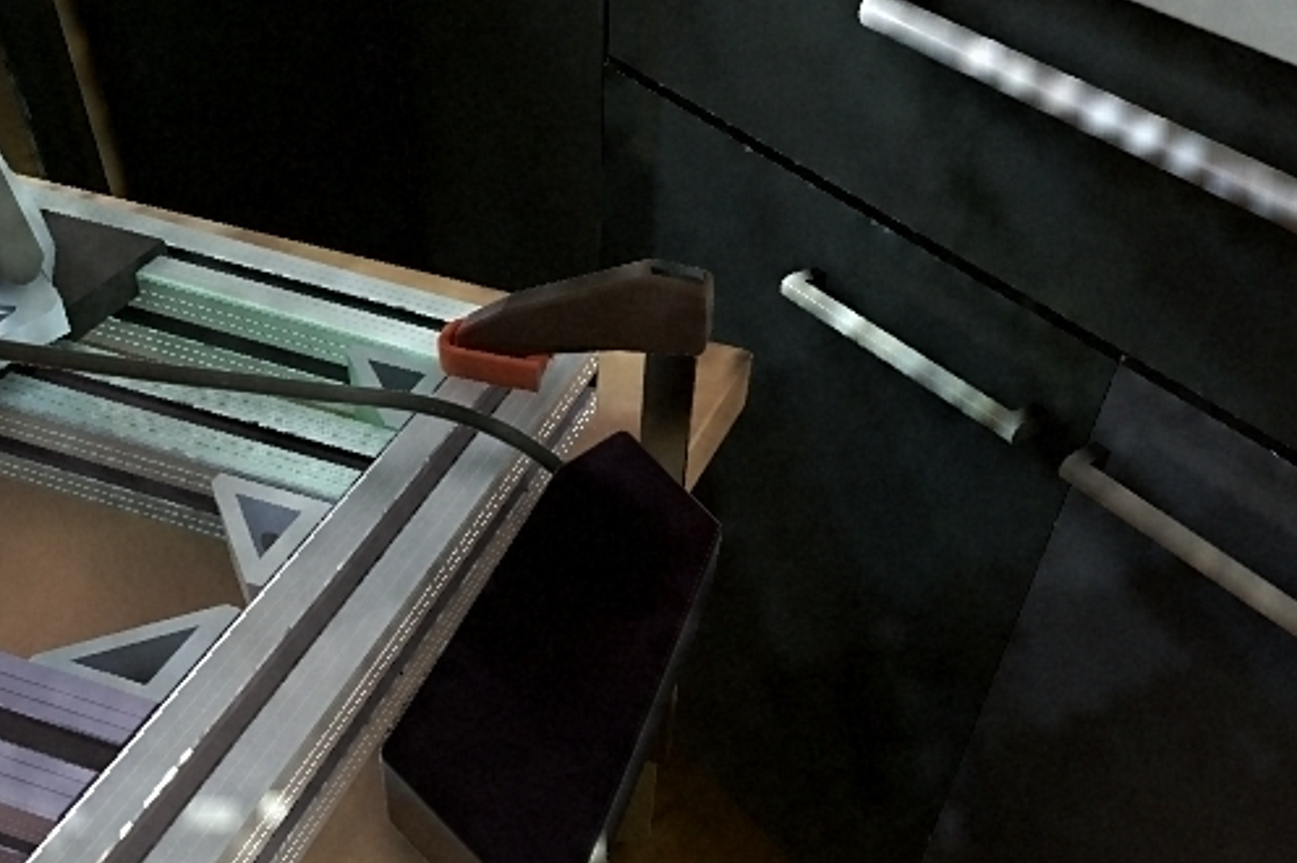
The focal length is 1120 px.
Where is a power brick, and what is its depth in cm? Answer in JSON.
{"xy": [602, 621], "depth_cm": 31.4}
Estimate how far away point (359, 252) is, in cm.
101.9
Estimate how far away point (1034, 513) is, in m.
0.612
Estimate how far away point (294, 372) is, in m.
0.418
